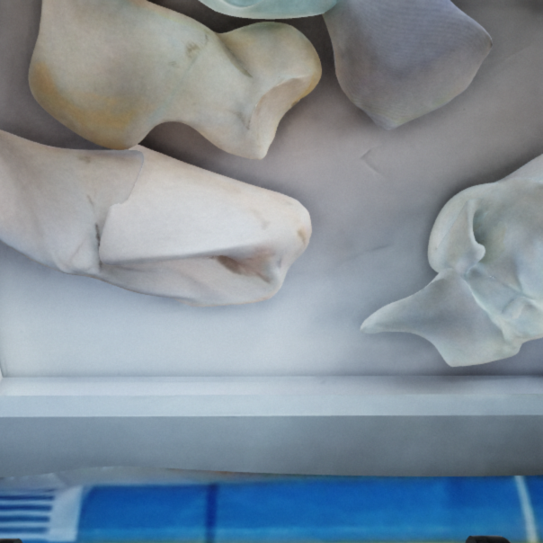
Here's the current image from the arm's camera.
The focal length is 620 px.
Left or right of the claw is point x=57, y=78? left
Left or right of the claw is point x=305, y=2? right
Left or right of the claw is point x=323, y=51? right
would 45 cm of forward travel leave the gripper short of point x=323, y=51 no
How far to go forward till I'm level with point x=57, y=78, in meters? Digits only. 0.24
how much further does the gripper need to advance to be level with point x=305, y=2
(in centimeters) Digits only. 22
